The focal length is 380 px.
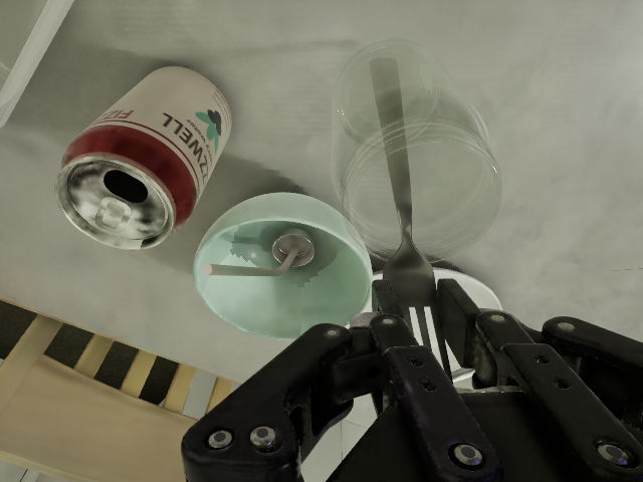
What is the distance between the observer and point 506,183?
0.307m

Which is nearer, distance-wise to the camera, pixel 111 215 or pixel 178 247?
pixel 111 215

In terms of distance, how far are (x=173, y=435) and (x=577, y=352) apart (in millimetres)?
540

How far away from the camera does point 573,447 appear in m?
0.067

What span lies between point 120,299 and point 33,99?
21.9 centimetres

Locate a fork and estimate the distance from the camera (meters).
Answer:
(417, 288), 0.169 meters

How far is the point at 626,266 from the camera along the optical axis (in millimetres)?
363

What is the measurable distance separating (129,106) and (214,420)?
173mm

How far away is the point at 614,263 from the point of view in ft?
1.185

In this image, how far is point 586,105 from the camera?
26.5 cm

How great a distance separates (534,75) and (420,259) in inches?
6.85

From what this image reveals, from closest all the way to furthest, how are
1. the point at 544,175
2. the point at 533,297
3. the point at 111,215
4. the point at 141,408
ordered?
the point at 111,215 → the point at 544,175 → the point at 533,297 → the point at 141,408

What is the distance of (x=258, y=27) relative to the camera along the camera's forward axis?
23.8cm

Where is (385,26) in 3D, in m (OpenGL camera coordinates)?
(0.040, 0.134, -0.236)

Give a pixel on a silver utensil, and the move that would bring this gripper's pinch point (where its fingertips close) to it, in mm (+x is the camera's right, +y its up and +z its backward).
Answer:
(290,241), offset (-67, 25, -178)

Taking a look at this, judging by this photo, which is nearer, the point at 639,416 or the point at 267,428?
the point at 267,428

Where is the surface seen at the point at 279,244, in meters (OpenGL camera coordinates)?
(-0.038, -0.003, -0.347)

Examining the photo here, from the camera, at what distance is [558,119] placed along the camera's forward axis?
0.892 feet

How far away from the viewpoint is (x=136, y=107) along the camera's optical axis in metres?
0.193
